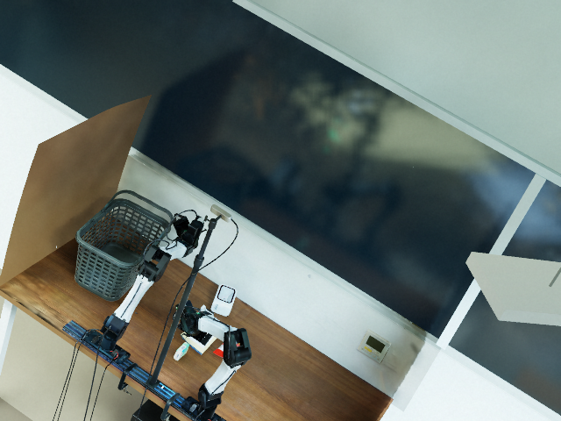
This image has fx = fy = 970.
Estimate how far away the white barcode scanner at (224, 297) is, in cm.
461.6
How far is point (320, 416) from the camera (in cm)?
415.3
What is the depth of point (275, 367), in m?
4.299
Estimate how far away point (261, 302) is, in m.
4.540
